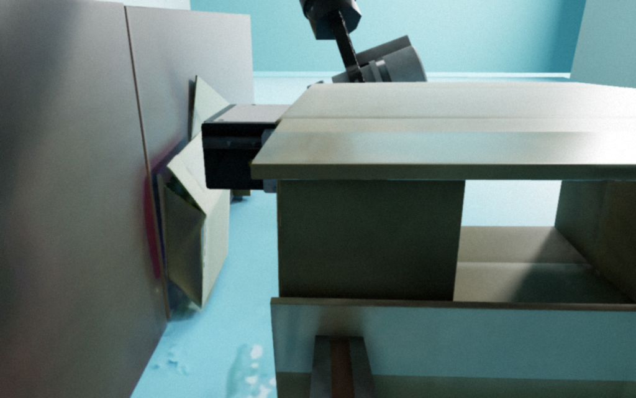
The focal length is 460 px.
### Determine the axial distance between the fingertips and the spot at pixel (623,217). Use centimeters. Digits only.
8.7

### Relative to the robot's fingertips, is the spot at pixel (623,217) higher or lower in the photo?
higher

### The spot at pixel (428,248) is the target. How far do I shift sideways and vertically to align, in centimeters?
right 2.3, up 3.0

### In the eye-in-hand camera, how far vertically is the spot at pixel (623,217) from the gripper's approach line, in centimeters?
up 0.5

